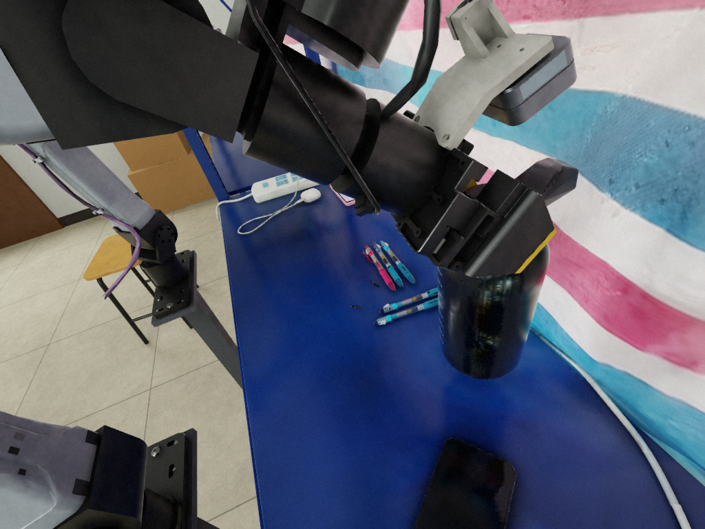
Which is the closer of the two, the white power strip at column 273, row 191 or the white cable at column 649, row 457? Tell me briefly.
The white cable, it seems.
How much farther than the spot at pixel column 556, row 355 is the spot at pixel column 112, row 426 from the camera? Roughly is fine. Tell me briefly.
Just about 34 inches.
Of the spot at pixel column 414, row 408 and the spot at pixel column 216, row 338, is the latter farther from the camera? Return a boolean.
true
Say which is nearer to the lens: the spot at pixel column 520, row 293 or the spot at pixel column 328, row 423. Tell me briefly.
The spot at pixel column 520, row 293, it seems.
Depth to the spot at pixel column 252, row 385, please. Roughly is fine. Tell me briefly.
I'd estimate 19 inches.
Please determine how far apart the white power strip at column 273, row 191 and the white cable at column 649, row 457 are. Roughly is fine. Tell me briefly.
They're about 35 inches apart.
How far is the spot at pixel column 414, row 408 from the spot at pixel column 216, row 338? Roughly is fine. Tell me briefly.
Estimated: 22 inches.
how far away is the spot at pixel column 252, row 385 from the spot at pixel column 328, row 423
Roughly is fine. Tell me briefly.
About 5 inches, straight-line.
